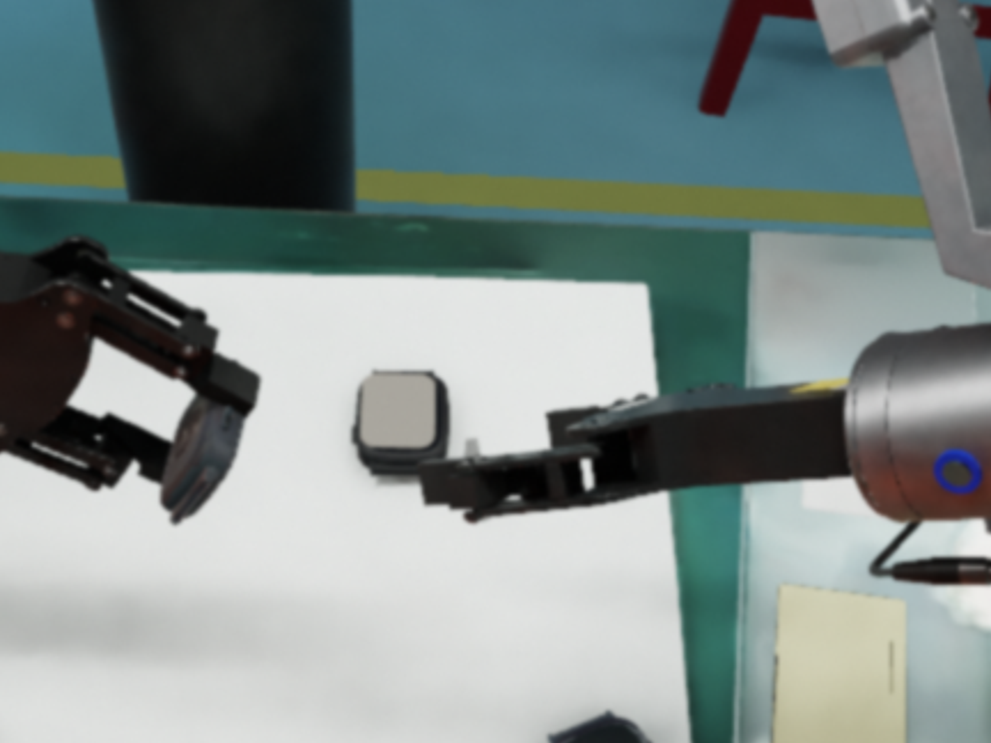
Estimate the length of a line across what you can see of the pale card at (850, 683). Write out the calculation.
Actual size ≈ 5.4 cm
Endpoints: (773, 680), (905, 686)
Apparent size = √((905 - 773)² + (686 - 680)²) = 132 px
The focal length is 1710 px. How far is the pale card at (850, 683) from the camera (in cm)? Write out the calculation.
Distance = focal length × actual size / apparent size = 1710 × 5.4 / 132 = 70.0 cm
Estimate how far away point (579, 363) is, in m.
0.795
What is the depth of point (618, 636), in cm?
71.7
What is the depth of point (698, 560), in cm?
73.9
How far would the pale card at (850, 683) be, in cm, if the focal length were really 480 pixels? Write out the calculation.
Distance = focal length × actual size / apparent size = 480 × 5.4 / 132 = 19.6 cm
